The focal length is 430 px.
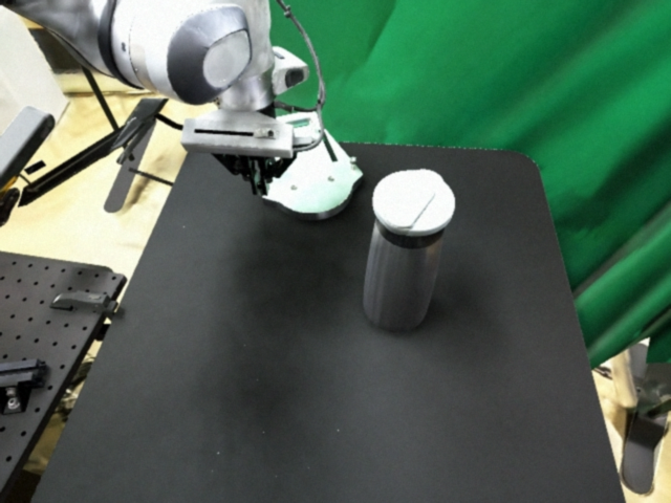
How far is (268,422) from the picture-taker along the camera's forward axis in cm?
55.1

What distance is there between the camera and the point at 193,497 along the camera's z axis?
1.650 ft

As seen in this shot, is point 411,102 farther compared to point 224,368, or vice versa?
point 411,102

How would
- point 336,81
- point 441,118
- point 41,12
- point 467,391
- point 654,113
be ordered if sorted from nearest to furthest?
point 41,12
point 467,391
point 654,113
point 441,118
point 336,81

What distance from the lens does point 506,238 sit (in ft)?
2.359

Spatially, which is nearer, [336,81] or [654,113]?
[654,113]

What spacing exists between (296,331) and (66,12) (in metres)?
0.451

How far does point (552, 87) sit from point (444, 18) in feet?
0.702

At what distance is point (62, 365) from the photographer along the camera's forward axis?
0.603 m

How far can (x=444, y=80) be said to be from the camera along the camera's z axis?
0.795 metres

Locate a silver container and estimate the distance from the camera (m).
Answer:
(388, 268), 0.505 m

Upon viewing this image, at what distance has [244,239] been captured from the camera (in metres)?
0.728

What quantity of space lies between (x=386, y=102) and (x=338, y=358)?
1.888ft

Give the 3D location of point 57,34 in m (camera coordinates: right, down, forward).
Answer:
(-0.271, -0.211, 0.417)

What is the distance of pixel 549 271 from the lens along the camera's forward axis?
678 millimetres

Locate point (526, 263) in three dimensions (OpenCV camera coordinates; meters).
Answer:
(0.307, 0.019, 0.688)

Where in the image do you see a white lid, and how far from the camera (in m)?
(408,196), 0.455 m

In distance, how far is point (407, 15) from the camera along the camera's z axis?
76.3 cm

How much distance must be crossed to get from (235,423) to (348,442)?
147 millimetres
